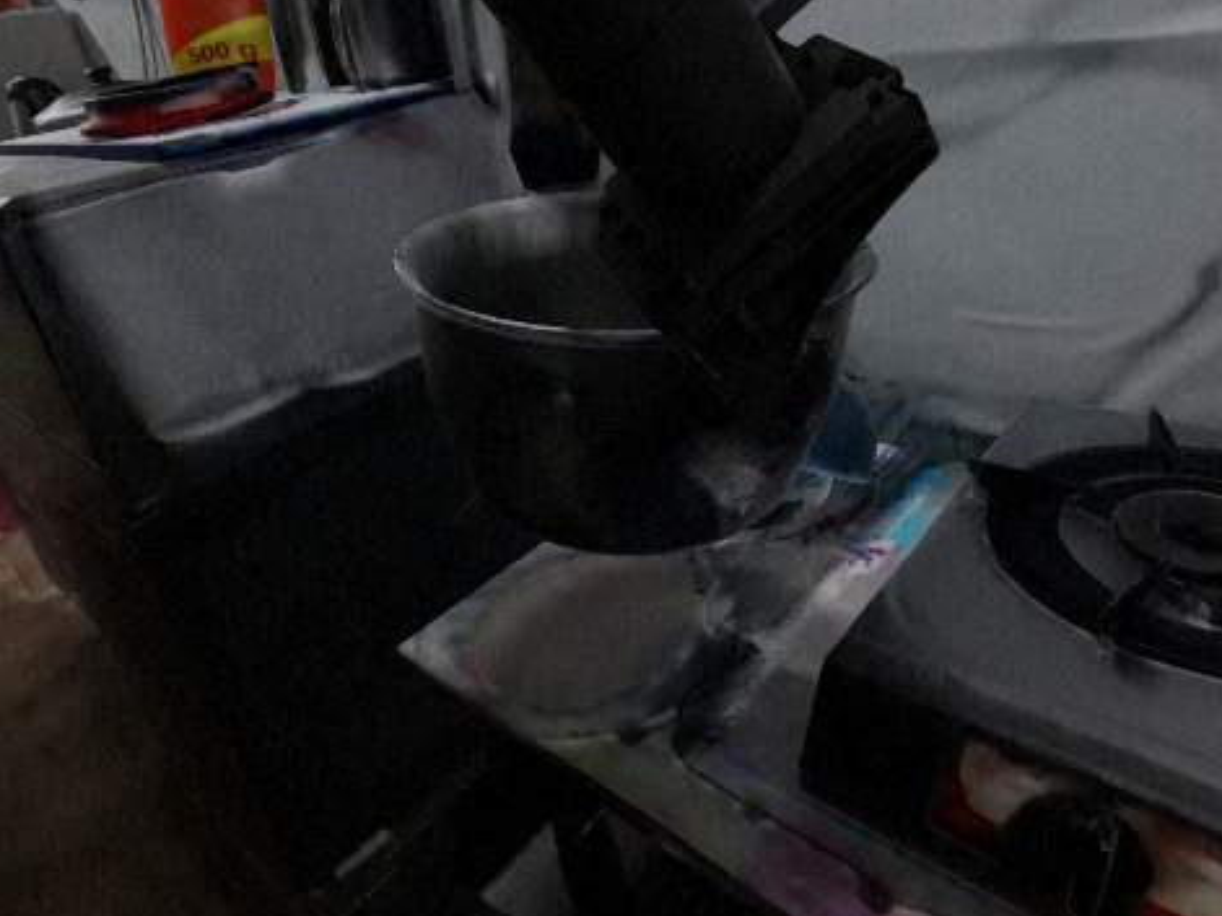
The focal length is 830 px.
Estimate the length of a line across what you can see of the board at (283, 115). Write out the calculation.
True size: about 39.9 cm
Edge pixels: (58, 155), (456, 86)
Apparent size = sqrt((456 - 58)^2 + (155 - 86)^2) = 404 px
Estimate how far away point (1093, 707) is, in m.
0.37
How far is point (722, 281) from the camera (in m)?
0.26
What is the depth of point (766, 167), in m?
0.24
